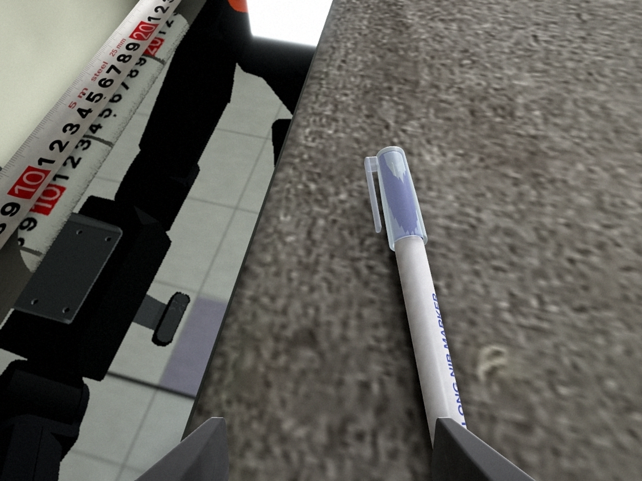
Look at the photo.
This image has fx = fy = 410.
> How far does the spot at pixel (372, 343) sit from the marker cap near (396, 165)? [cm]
About 6.7 cm.
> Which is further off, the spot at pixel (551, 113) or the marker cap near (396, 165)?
The spot at pixel (551, 113).
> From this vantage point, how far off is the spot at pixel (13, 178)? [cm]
About 15.6 cm.
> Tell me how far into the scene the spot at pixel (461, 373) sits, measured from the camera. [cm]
About 13.2 cm.
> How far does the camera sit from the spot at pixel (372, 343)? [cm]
About 13.6 cm.
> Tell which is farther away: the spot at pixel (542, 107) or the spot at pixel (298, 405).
The spot at pixel (542, 107).
